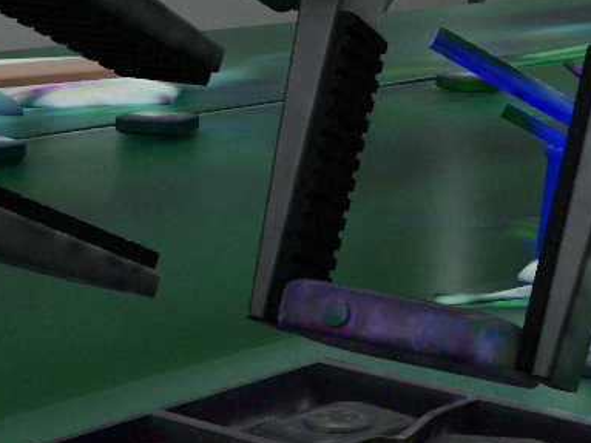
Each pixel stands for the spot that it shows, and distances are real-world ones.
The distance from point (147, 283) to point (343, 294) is 5 cm.
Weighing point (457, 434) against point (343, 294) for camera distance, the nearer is point (343, 294).
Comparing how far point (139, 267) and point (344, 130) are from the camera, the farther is point (344, 130).
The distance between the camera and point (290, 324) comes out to 36 cm.
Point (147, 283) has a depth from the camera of 32 cm.
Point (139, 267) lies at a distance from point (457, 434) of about 26 cm.
